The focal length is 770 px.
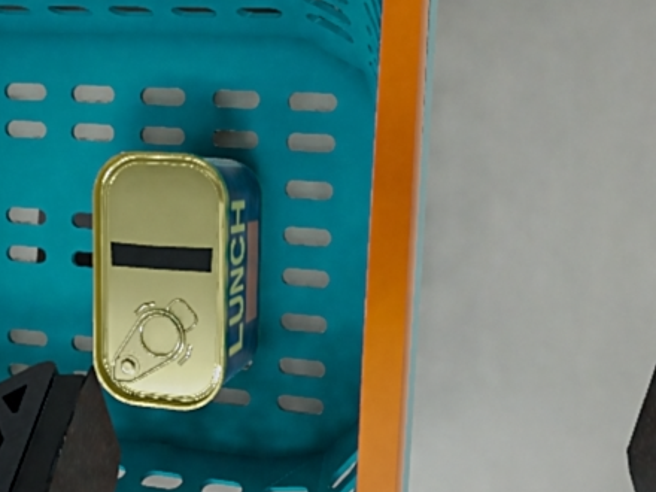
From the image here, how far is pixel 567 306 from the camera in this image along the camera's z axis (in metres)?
0.310

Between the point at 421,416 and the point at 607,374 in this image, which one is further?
the point at 421,416

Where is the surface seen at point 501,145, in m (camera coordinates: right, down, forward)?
(0.070, -0.041, 0.310)

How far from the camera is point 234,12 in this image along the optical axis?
0.303 m

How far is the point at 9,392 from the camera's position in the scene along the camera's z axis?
0.313ft

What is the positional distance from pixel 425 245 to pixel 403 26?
181 mm

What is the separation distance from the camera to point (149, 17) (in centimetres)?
31.8

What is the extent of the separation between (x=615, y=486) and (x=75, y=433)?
27.6 cm

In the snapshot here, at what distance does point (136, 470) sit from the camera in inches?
13.40

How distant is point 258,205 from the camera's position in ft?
1.069

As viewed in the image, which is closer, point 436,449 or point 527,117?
point 527,117

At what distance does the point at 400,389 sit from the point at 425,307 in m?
0.171

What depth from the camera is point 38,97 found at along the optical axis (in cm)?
36.0

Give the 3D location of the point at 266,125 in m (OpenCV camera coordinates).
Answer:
(-0.026, -0.051, 0.331)

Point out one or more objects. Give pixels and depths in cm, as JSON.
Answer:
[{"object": "teal basket", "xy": [377, 304], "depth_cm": 15.5}]

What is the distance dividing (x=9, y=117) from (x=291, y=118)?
13.5 centimetres

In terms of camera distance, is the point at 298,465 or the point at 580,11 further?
the point at 298,465

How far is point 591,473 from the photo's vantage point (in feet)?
1.032
